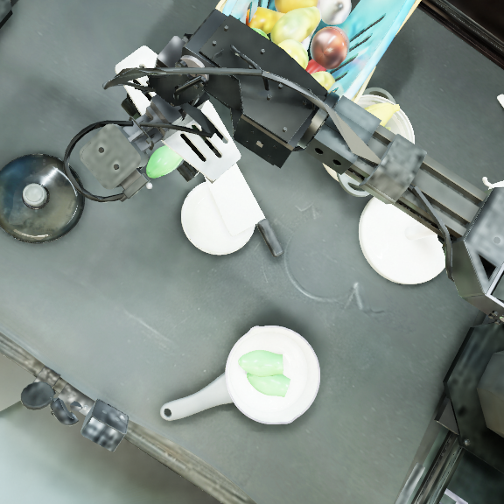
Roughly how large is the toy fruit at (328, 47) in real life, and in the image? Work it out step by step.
Physical size ~ 5.2 cm
Edges: (313, 37), (344, 58)
Size in the image = sqrt((344 - 313)**2 + (58 - 37)**2) = 37 px
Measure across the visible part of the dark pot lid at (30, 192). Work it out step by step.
Physical size ~ 11.2 cm
Edges: (12, 161), (57, 238)
Size in the image = sqrt((57 - 12)**2 + (238 - 161)**2) = 89 px
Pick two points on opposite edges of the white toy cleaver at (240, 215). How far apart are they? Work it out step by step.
Physical size ~ 5.2 cm
Edges: (225, 224), (259, 206)
Size in the image = sqrt((259 - 225)**2 + (224 - 206)**2) = 38 px
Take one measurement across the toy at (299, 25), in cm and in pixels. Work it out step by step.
Physical size ~ 6.5 cm
Edges: (272, 28), (318, 23)
Size in the image = sqrt((318 - 272)**2 + (28 - 23)**2) = 46 px
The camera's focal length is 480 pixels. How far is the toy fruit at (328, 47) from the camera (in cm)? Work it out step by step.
Depth = focal length * physical size / size in the image = 480 * 5.2 / 37 = 67.5 cm
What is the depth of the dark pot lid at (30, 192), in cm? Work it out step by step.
Depth = focal length * physical size / size in the image = 480 * 11.2 / 89 = 60.4 cm
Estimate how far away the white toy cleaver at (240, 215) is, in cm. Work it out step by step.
Depth = focal length * physical size / size in the image = 480 * 5.2 / 38 = 65.7 cm
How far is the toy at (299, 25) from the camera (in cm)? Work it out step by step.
Depth = focal length * physical size / size in the image = 480 * 6.5 / 46 = 67.8 cm
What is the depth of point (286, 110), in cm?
34.9
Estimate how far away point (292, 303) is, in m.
0.643
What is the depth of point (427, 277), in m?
0.663
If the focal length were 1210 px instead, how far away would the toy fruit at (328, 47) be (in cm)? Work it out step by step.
Depth = focal length * physical size / size in the image = 1210 * 5.2 / 37 = 170.1 cm
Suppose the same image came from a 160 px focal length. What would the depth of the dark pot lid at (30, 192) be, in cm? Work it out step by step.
Depth = focal length * physical size / size in the image = 160 * 11.2 / 89 = 20.1 cm
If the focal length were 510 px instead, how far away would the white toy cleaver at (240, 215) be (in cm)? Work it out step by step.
Depth = focal length * physical size / size in the image = 510 * 5.2 / 38 = 69.8 cm
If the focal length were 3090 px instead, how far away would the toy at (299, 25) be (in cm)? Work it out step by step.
Depth = focal length * physical size / size in the image = 3090 * 6.5 / 46 = 436.6 cm
